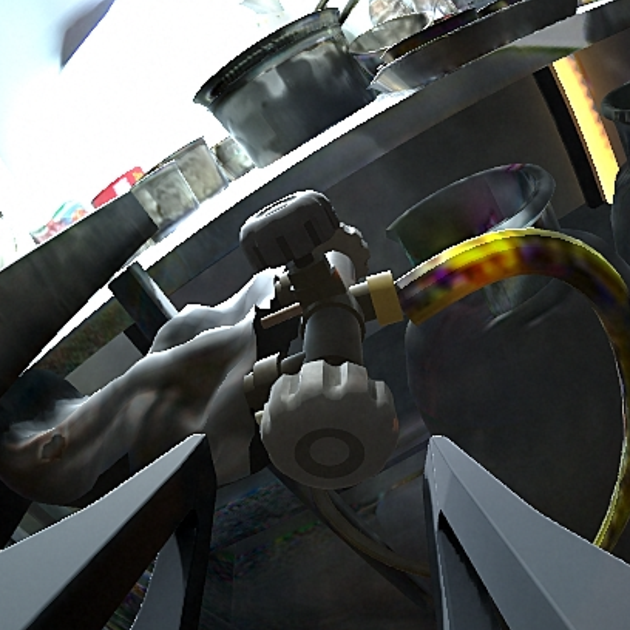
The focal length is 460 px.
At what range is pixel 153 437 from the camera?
0.395ft

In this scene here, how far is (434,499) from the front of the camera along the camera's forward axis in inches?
3.02

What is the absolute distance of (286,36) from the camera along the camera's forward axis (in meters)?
0.528

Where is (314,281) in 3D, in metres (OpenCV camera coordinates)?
(0.000, -0.009, 0.130)

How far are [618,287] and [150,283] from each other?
0.347m

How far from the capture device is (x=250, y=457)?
0.330 feet

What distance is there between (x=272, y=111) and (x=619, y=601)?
2.100 feet

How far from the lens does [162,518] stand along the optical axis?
0.198 ft

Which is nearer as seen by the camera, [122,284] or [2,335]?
[2,335]

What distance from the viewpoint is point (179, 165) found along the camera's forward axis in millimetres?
853

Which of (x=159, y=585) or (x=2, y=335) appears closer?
(x=159, y=585)

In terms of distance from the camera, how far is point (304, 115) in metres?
0.586

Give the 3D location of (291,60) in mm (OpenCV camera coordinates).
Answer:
(-35, -338, 546)

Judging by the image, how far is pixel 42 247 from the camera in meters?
0.223

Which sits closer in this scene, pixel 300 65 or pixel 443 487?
pixel 443 487

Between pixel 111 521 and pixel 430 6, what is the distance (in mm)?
1180

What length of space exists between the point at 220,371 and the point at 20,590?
0.105 meters
